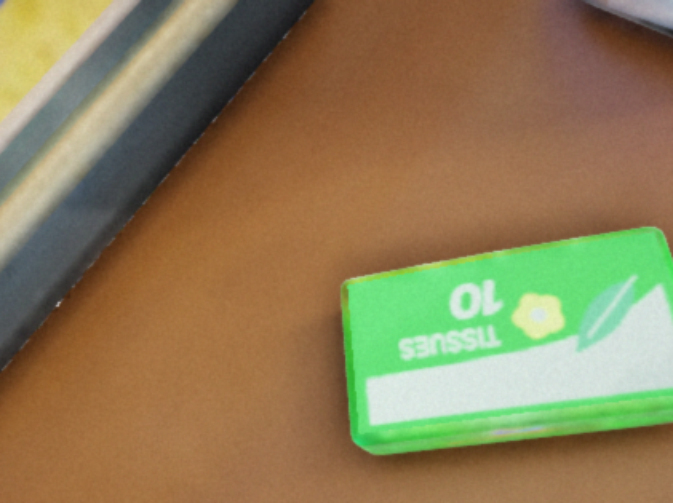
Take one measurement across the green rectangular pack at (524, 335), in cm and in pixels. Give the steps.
Actual size ≈ 4.7 cm
Opposite edges: (515, 247), (536, 437)
Apparent size = √((536 − 515)² + (437 − 247)²) = 191 px
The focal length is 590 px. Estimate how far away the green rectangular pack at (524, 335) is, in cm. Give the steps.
Distance from the camera = focal length × actual size ÷ apparent size = 590 × 4.7 ÷ 191 = 14.5 cm
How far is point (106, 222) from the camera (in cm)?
19.9
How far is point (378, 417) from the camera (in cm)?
14.1
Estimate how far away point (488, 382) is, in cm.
13.7
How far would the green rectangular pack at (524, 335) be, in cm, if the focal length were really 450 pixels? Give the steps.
Distance from the camera = focal length × actual size ÷ apparent size = 450 × 4.7 ÷ 191 = 11.1 cm
